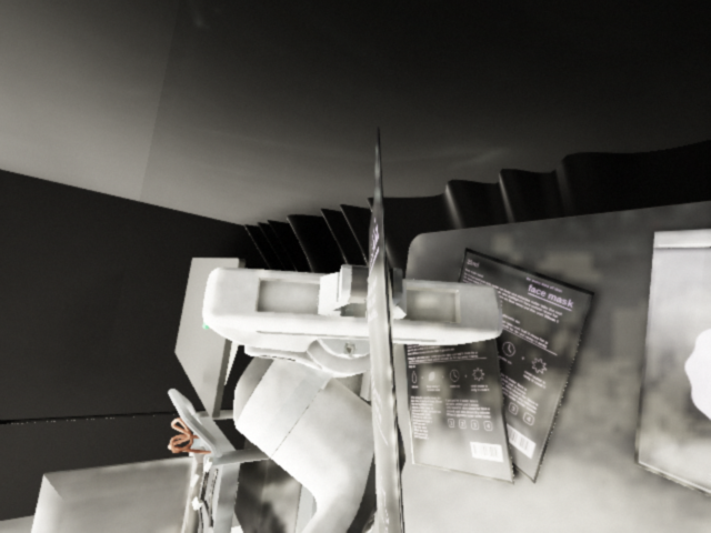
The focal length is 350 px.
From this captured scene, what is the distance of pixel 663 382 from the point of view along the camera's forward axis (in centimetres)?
24.3

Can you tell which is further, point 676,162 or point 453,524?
point 676,162

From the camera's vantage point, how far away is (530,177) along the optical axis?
1060 millimetres

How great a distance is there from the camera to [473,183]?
119.8 cm

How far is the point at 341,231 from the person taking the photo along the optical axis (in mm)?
1899

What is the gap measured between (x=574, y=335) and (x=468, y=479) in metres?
0.186

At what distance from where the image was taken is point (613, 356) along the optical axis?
274 mm

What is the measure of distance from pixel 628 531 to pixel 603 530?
0.017 m

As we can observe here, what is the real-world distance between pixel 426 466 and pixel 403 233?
1212 mm

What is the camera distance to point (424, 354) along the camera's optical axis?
42.5cm

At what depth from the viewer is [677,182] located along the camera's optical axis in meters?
0.835

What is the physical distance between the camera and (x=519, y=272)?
13.66 inches

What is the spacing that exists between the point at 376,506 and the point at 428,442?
0.412ft

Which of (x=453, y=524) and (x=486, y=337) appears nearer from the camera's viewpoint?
(x=486, y=337)

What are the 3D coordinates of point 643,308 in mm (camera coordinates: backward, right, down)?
(-264, 218, 31)

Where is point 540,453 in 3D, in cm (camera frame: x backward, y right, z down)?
(-30.4, 16.1, 16.3)

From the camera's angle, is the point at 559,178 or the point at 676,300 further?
the point at 559,178
